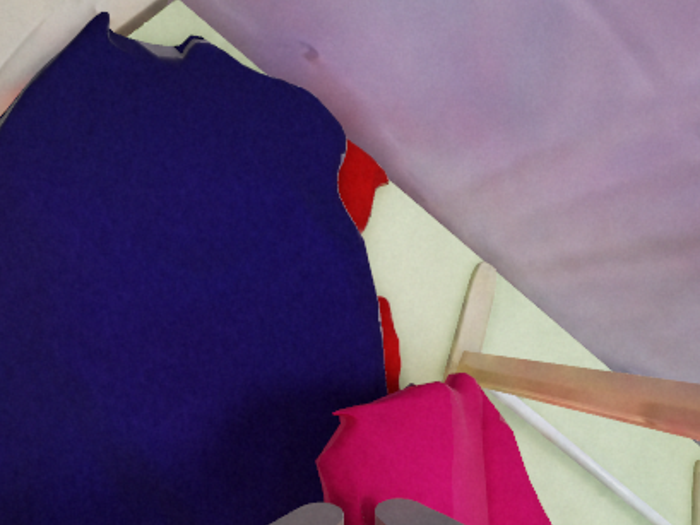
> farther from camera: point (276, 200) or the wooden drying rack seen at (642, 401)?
Point (276, 200).
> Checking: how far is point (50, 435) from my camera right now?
235mm.
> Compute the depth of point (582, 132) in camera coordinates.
317mm.
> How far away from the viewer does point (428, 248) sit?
439mm.
